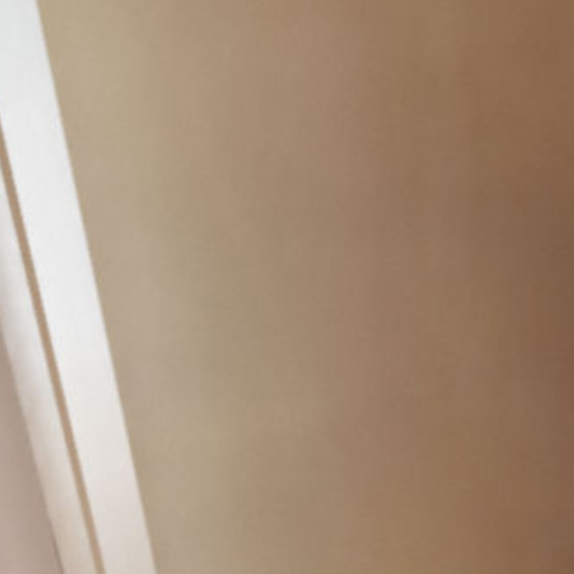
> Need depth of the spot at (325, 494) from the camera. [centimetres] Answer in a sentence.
The spot at (325, 494) is at a depth of 8.8 centimeters.
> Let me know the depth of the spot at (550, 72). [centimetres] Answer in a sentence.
In camera coordinates, the spot at (550, 72) has a depth of 8.7 centimeters.
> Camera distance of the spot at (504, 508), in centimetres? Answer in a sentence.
The camera depth at the spot at (504, 508) is 9.6 centimeters.
